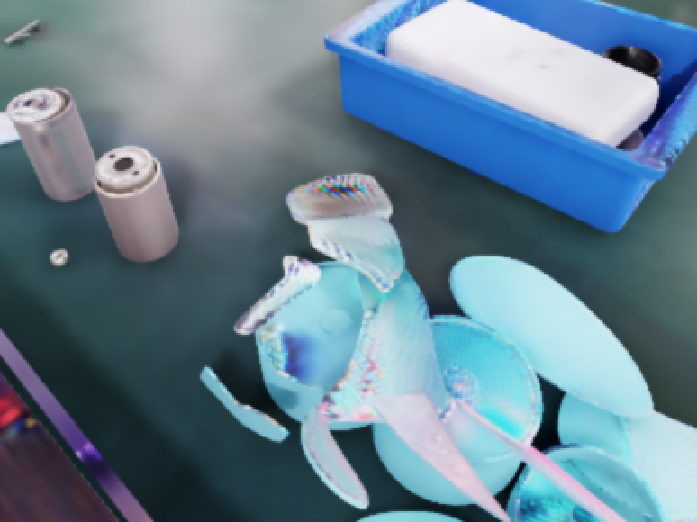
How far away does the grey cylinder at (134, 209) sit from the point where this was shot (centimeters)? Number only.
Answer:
29.9
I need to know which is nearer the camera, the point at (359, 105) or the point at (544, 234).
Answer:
point at (544, 234)
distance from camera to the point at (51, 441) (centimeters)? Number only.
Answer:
21.8
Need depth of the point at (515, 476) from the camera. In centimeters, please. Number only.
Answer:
26.3
